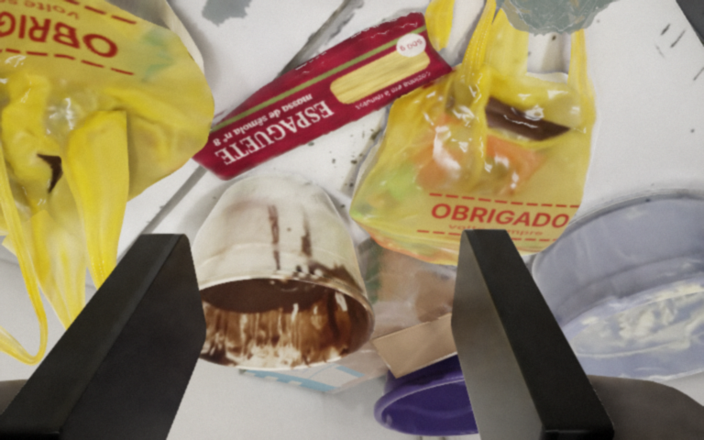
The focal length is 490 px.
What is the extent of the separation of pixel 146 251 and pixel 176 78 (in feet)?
1.06

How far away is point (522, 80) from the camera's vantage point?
442 mm

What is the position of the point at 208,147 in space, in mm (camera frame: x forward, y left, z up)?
(483, 143, 72)

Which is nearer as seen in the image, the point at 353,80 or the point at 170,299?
the point at 170,299

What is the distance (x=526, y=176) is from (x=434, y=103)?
4.20 inches

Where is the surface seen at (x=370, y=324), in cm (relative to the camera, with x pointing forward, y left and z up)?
(49.3, -1.9, -10.6)

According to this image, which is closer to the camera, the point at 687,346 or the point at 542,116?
the point at 542,116

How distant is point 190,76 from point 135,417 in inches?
13.75

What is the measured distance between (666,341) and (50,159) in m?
0.82

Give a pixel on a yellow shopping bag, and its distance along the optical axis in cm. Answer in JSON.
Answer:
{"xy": [456, 140], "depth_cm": 44.7}

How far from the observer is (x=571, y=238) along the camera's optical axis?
2.047 feet

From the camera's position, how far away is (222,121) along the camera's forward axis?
0.47 m

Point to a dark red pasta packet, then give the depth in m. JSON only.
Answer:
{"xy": [344, 72], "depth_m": 0.430}

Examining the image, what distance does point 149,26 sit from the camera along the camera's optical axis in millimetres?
344

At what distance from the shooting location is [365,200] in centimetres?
50.9

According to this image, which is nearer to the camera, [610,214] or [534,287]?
[534,287]

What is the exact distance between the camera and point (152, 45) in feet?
1.12

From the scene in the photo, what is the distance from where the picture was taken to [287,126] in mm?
469

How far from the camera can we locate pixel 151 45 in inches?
13.43
